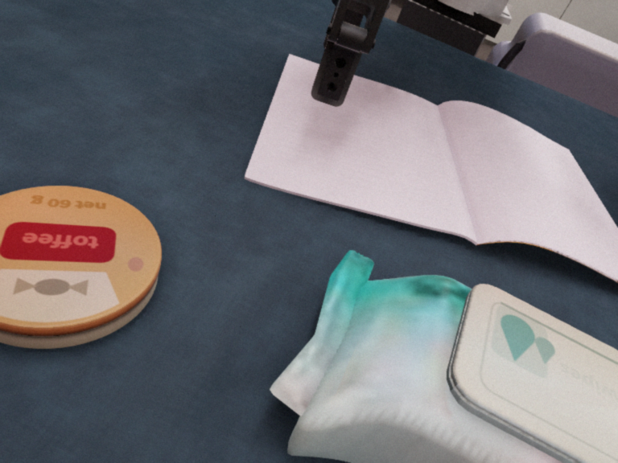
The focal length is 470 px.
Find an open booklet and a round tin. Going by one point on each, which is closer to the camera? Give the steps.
Open booklet: pixel (475, 170), depth: about 35.8 cm
Round tin: pixel (93, 276), depth: about 18.7 cm
Depths: 18.7 < 35.8
Closer: round tin
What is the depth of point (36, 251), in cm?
18.7
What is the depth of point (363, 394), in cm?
15.8
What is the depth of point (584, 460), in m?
0.148
